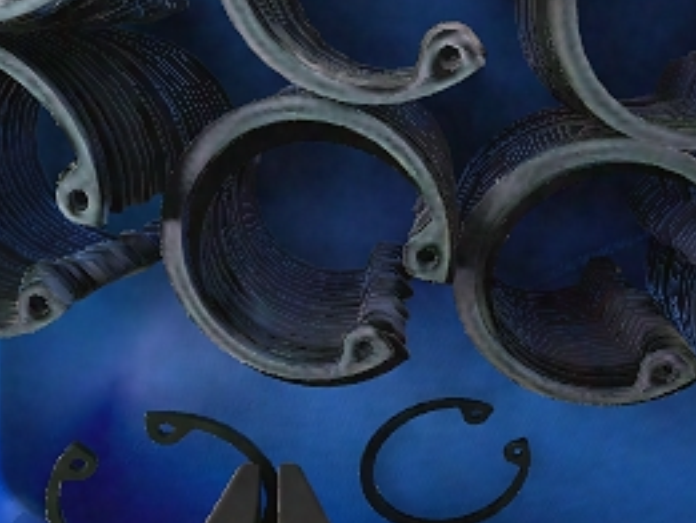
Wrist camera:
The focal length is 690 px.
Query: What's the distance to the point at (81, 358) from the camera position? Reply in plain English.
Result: Around 5.0 inches.
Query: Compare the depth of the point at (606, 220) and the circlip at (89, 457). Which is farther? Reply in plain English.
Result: The point at (606, 220) is farther.
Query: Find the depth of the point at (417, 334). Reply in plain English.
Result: I'd say 5.2 inches.
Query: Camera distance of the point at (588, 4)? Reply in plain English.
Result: Depth: 4.3 inches.
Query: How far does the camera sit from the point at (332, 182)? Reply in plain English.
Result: Roughly 4.6 inches.
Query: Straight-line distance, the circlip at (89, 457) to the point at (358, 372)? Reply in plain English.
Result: Somewhere around 1.7 inches.
